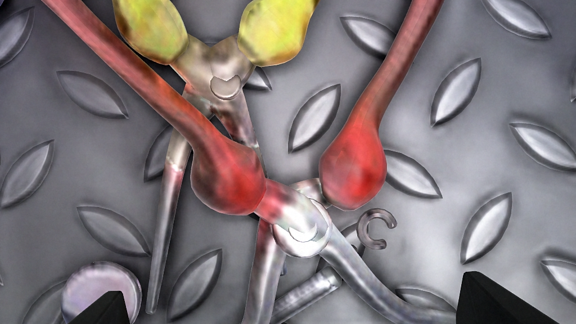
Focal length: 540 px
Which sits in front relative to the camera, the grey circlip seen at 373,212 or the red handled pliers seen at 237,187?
The red handled pliers, it seems.

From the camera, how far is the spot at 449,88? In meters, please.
Approximately 0.179m.

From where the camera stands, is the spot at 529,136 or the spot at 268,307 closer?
I'd say the spot at 268,307.

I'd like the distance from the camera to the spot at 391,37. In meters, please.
Somewhere near 0.181m.

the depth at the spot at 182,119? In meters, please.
About 0.153m from the camera.

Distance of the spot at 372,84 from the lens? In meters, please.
Roughly 0.163m from the viewpoint.

